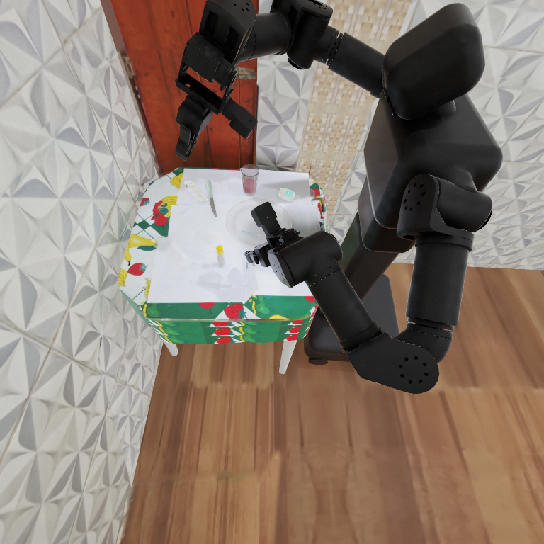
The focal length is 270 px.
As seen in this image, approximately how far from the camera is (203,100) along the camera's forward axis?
0.570 m

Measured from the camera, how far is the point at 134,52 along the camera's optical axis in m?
0.888

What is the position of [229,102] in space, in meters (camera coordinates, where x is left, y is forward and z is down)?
(0.089, 0.583, -0.360)

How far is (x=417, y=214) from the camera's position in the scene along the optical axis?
1.602ft

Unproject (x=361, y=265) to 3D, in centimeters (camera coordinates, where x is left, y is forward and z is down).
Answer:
(-30.7, 94.1, -2.3)

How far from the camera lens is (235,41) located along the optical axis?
20.29 inches

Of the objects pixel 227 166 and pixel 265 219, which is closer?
pixel 265 219

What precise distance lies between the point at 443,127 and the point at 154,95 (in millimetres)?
957

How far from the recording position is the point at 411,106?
0.528 meters

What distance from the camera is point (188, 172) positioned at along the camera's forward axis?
1133mm

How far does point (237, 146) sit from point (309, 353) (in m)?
1.014

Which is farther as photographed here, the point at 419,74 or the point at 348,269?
the point at 348,269

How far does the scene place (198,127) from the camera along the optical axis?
59.6 cm

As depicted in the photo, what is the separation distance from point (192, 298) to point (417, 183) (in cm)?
65.1

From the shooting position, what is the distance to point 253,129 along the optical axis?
110.3cm

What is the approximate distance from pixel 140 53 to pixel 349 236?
36.25 inches

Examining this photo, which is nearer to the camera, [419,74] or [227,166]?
[419,74]

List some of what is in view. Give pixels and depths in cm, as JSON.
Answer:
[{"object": "clear cup", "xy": [249, 174], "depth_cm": 106.4}]
